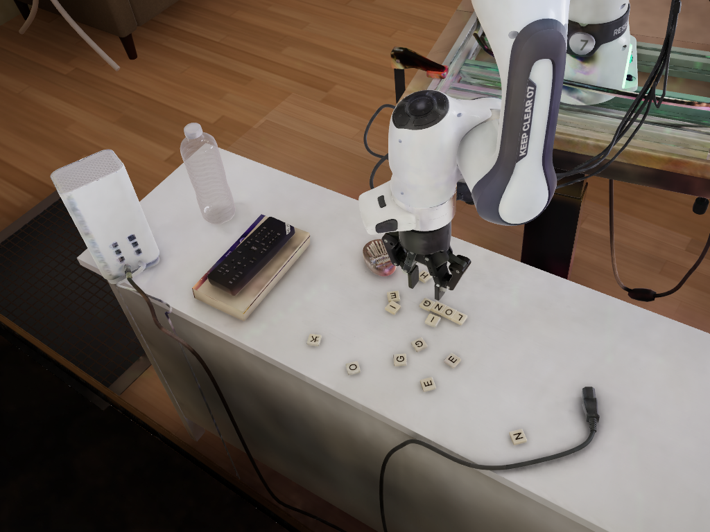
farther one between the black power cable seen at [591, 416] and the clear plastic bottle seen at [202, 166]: the clear plastic bottle
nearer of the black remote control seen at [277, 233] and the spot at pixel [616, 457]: the spot at pixel [616, 457]
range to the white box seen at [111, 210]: 1168 mm
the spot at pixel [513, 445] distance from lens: 1007 mm
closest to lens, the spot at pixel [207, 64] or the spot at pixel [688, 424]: the spot at pixel [688, 424]
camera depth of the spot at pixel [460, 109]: 904 mm
